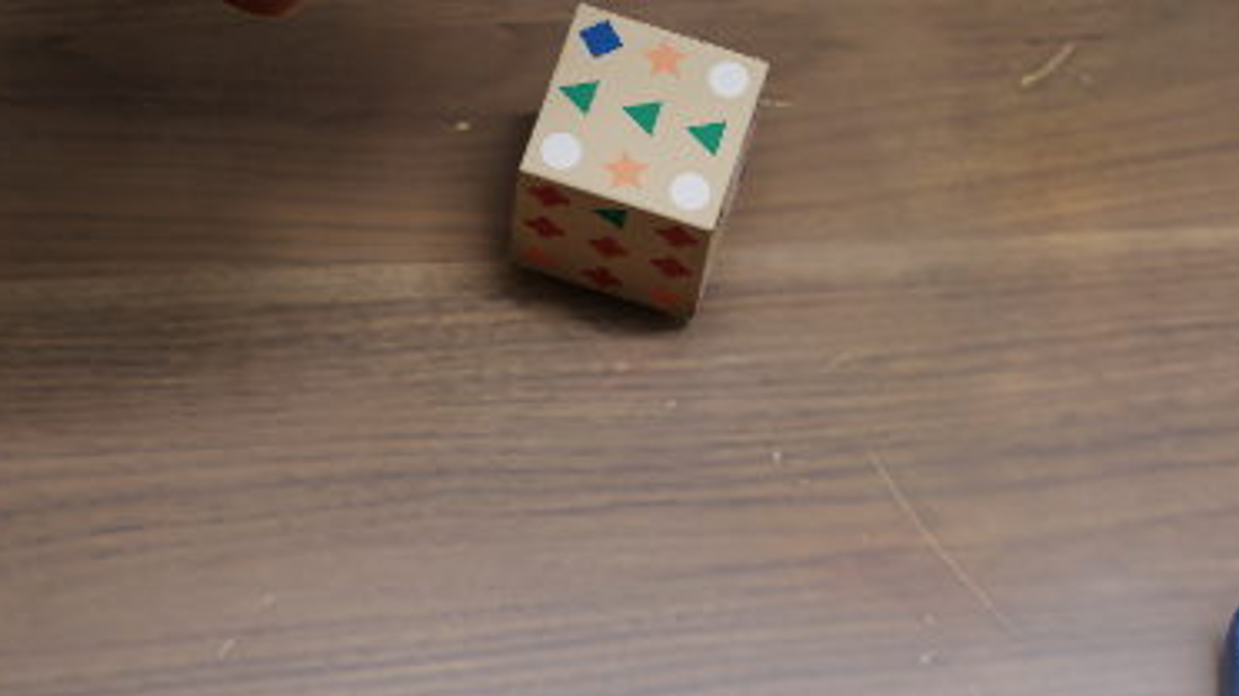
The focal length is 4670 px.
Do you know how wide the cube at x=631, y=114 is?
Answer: It's about 0.06 m across.
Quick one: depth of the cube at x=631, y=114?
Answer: The camera is 1.30 m from the cube at x=631, y=114.
